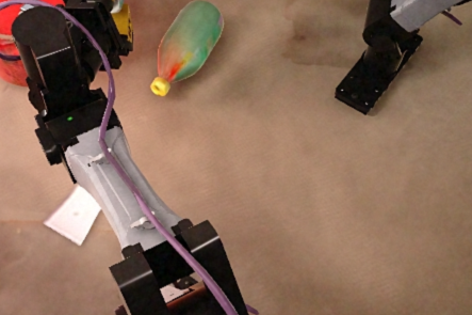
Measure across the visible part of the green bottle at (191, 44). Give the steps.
Physical size ≈ 8.4 cm
Opposite edges: (168, 29), (207, 55)
Size in the image = √((207 - 168)² + (55 - 29)²) = 47 px
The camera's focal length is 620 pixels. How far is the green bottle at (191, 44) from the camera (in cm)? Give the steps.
Distance from the camera = focal length × physical size / size in the image = 620 × 8.4 / 47 = 110.8 cm
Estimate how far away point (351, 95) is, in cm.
107.3
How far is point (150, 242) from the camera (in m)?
0.510
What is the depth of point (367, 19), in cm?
100.3
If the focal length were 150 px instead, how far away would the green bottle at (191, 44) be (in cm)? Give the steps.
Distance from the camera = focal length × physical size / size in the image = 150 × 8.4 / 47 = 26.8 cm
